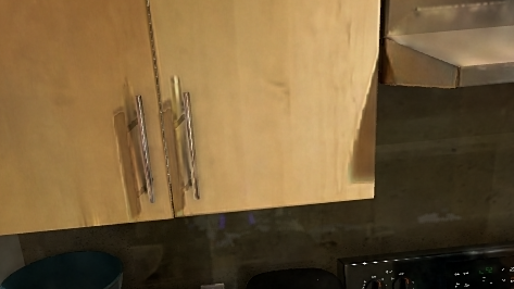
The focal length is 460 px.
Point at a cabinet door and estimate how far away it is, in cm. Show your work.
Pixel: (249, 48)
Opposite edges: (155, 58), (379, 58)
Size in pixels = 379 - 155 = 224 px
Real size ≈ 41.3 cm
Distance from the camera = focal length · real size / size in pixels = 460 · 41.3 / 224 = 84.8 cm
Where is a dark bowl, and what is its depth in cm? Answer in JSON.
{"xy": [51, 287], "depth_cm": 124.2}
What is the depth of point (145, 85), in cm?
84.8
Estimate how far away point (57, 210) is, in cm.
91.8
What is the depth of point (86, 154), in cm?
88.5
